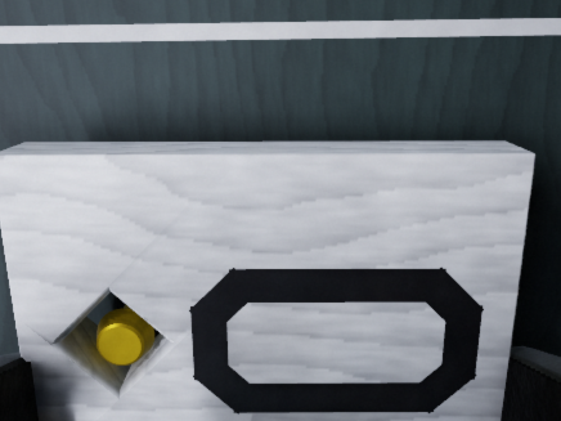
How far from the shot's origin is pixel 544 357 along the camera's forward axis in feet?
0.238

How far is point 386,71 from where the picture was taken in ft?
0.272

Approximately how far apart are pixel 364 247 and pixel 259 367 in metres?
0.022

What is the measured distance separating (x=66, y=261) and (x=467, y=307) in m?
0.053

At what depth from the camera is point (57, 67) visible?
3.24 inches

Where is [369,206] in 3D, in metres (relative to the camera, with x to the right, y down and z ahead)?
(0.011, 0.000, 0.069)

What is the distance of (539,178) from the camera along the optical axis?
88 mm

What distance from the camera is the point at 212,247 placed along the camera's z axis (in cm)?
7.1

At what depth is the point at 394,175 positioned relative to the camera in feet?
0.223

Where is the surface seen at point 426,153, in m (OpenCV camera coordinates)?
(0.018, -0.007, 0.067)

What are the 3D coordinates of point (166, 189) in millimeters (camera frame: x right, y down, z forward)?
(-14, -3, 69)

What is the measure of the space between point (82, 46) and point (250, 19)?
25 mm

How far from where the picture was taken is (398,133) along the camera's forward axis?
86 mm

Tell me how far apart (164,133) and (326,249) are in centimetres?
3.3

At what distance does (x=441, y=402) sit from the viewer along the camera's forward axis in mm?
77

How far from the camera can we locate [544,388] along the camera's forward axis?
65 mm

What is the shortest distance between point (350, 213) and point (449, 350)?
0.95 inches

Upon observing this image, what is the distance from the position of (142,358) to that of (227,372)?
0.046ft
